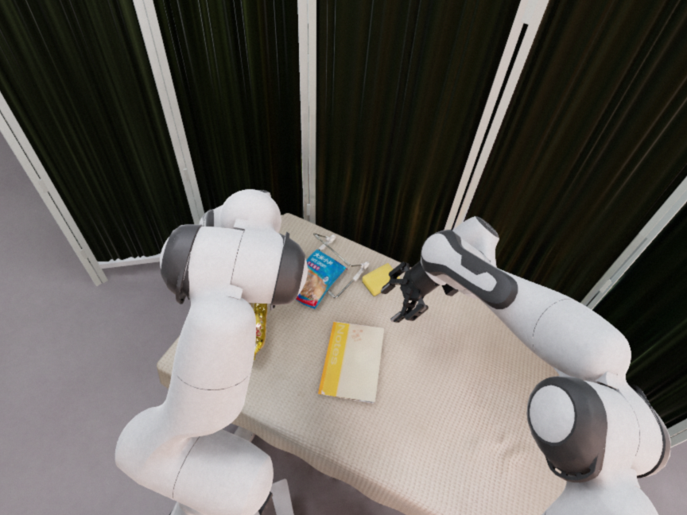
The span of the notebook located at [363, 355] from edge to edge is 0.15 m.
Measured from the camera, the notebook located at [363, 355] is 1.21 m away.
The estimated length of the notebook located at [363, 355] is 0.21 m.
